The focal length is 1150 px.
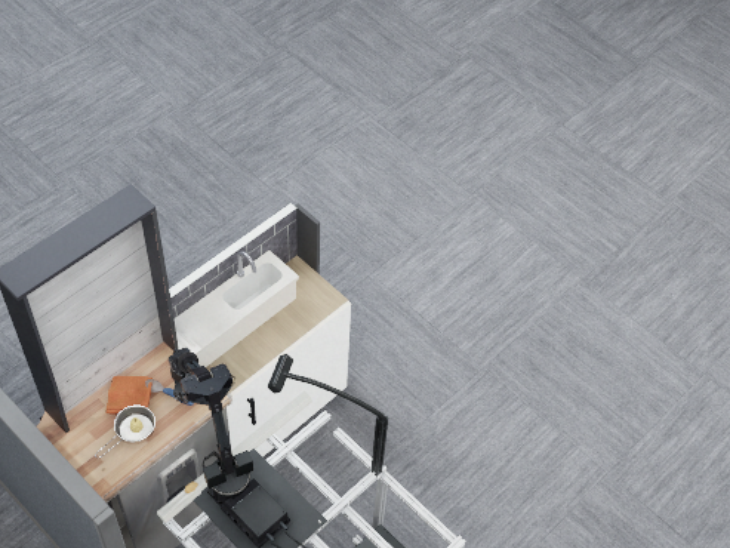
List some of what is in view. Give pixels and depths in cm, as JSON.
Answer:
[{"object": "silver pan", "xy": [125, 421], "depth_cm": 279.9}, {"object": "orange cloth", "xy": [131, 387], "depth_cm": 284.6}]

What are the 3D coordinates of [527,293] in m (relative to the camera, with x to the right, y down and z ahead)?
(0.538, 0.066, 3.803)

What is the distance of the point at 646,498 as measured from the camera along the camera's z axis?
3.390 m

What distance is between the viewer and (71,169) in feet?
13.234

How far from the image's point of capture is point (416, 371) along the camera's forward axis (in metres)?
3.614

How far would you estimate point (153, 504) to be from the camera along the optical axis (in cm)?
293.7

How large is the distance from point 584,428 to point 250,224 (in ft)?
4.267

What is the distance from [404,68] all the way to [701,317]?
4.815 ft

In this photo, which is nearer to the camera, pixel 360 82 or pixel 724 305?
pixel 724 305

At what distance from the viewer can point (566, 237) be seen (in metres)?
3.947

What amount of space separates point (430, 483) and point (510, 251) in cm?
91.2

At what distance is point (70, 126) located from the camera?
13.615 ft

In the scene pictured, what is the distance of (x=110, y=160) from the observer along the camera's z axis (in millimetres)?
4065

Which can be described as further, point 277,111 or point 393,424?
point 277,111

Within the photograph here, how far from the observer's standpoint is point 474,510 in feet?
10.985

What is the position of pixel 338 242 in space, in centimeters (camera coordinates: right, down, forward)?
(-9.0, -10.7, 389.6)

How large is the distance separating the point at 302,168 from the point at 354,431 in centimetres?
105.5

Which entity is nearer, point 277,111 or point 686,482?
point 686,482
